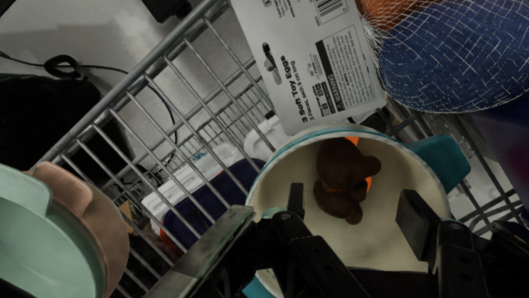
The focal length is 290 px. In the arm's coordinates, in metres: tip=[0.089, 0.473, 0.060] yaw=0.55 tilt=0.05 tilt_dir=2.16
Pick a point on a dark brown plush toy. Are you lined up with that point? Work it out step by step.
Dark brown plush toy: at (334, 170)
Spot straight below the gripper: (345, 188)
Gap right in the image ~ -0.008 m
Gap up in the image ~ 0.013 m
Image right, in the arm's axes = (cos(yaw), sin(yaw)) = (cos(0.55), sin(0.55)) = (0.853, 0.523)
Image up, in the arm's axes = (-sin(yaw), cos(yaw)) = (-0.523, 0.853)
Move = gap right * image right + gap up * image up = -0.008 * (0.853, 0.523) + 0.013 * (-0.523, 0.853) = (-0.014, 0.007) m
Target = tip + move = (0.089, 0.473) + (-0.014, 0.007) = (0.075, 0.480) m
Distance to move = sqrt((-0.014)**2 + 0.007**2) = 0.016 m
Lined up (within 0.02 m)? 0.016 < 0.02, so yes
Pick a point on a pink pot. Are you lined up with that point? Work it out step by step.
Pink pot: at (104, 220)
Spot straight below the gripper: (345, 188)
Gap right in the image ~ -0.164 m
Gap up in the image ~ -0.032 m
Image right, in the arm's axes = (cos(yaw), sin(yaw)) = (cos(0.55), sin(0.55)) = (0.853, 0.523)
Image up, in the arm's axes = (-sin(yaw), cos(yaw)) = (-0.523, 0.853)
Move = gap right * image right + gap up * image up = -0.164 * (0.853, 0.523) + (-0.032) * (-0.523, 0.853) = (-0.123, -0.113) m
Target = tip + move = (0.089, 0.473) + (-0.123, -0.113) = (-0.034, 0.360) m
Distance to move = sqrt((-0.123)**2 + (-0.113)**2) = 0.167 m
Lined up (within 0.02 m)? 0.167 >= 0.02, so no
